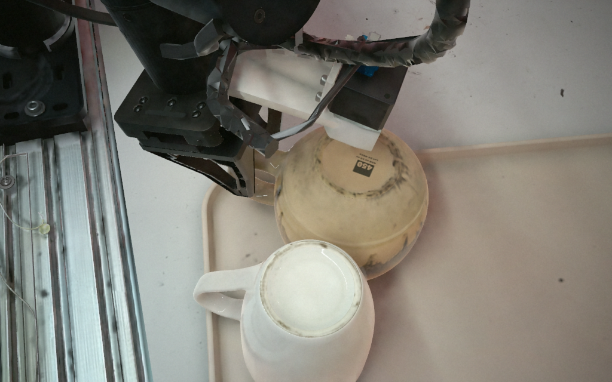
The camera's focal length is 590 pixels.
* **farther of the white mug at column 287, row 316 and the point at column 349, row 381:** the point at column 349, row 381
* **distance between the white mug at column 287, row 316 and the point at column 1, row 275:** 9.2 inches
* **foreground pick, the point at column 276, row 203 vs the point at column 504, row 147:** the point at column 276, row 203
